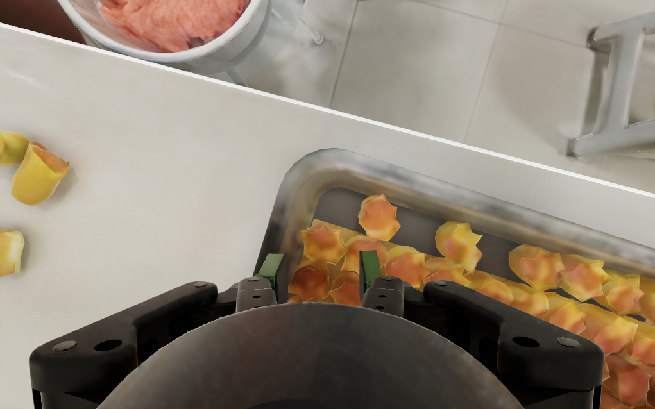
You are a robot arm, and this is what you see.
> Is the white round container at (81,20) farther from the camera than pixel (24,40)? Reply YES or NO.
YES
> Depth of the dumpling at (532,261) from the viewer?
roughly 26.9 cm
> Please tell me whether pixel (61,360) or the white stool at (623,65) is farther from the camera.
the white stool at (623,65)
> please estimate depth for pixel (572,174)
roughly 29.4 cm
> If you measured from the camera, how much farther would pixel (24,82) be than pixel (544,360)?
roughly 20.1 cm
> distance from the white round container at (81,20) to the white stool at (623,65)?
roughly 112.9 cm
